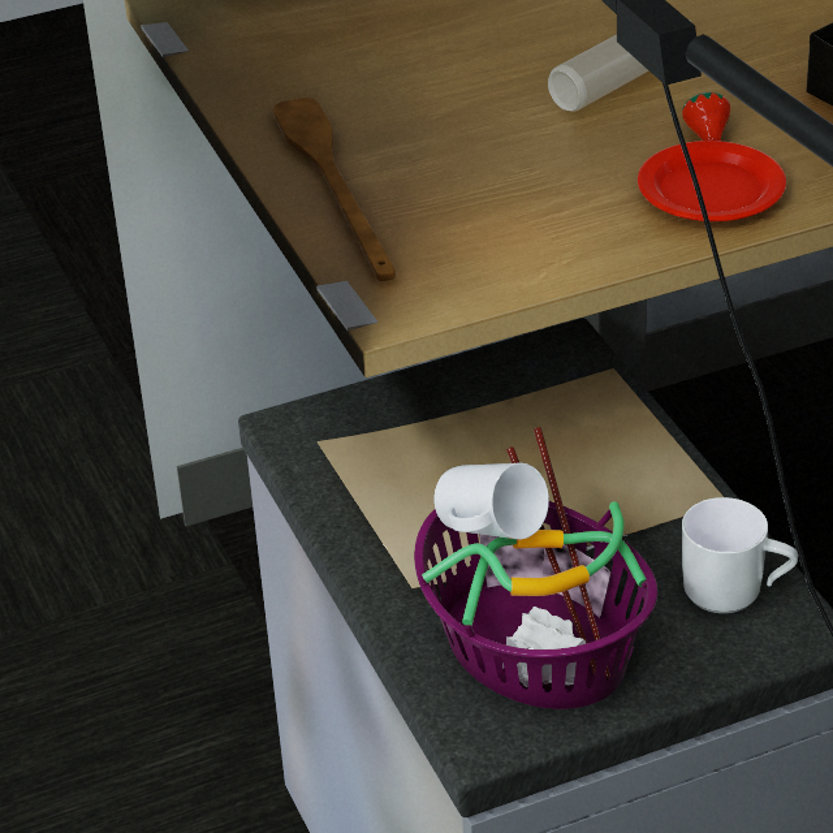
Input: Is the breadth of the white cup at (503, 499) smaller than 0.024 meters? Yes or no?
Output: No.
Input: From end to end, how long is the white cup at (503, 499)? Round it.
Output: around 0.1 meters
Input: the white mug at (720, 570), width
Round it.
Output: I'd estimate 0.1 meters.
